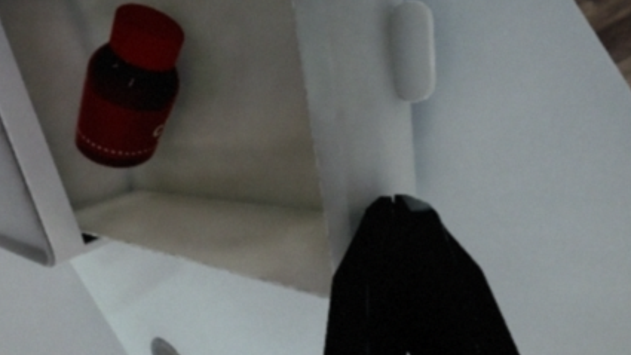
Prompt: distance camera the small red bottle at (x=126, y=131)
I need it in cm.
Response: Roughly 19.9 centimeters

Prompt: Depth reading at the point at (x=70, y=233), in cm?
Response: Roughly 21.0 centimeters

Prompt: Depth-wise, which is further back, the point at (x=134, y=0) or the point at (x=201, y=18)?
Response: The point at (x=134, y=0)

